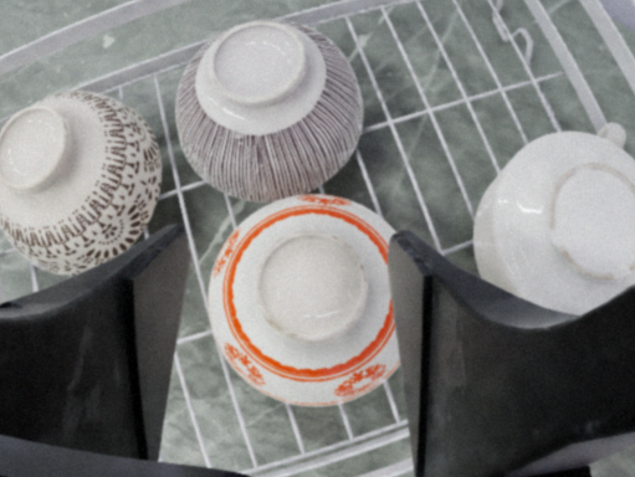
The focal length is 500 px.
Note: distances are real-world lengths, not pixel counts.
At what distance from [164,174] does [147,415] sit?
25.0 centimetres

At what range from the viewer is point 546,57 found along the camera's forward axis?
0.353 metres

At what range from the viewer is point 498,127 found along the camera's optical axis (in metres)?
0.340

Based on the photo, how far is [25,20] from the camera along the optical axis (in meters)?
0.376

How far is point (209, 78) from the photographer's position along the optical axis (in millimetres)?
244

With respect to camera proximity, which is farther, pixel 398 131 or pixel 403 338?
pixel 398 131

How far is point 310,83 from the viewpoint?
0.797ft

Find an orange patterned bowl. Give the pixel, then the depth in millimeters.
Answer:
(315, 287), 212 millimeters

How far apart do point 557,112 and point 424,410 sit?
1.009ft

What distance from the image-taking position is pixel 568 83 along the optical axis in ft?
1.139

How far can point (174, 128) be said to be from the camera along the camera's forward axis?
34.5 cm

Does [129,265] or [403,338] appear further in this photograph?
[403,338]

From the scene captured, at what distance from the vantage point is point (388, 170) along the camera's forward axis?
0.334 m

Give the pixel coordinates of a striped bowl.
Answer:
(270, 131)

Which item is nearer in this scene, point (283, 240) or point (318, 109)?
point (283, 240)

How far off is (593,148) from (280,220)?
16.8 cm

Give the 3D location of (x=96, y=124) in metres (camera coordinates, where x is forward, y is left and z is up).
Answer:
(0.248, 0.120, 0.060)

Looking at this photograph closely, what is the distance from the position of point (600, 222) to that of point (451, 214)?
118 millimetres

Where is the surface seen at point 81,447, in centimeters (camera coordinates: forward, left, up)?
(8.2, 4.5, -4.0)
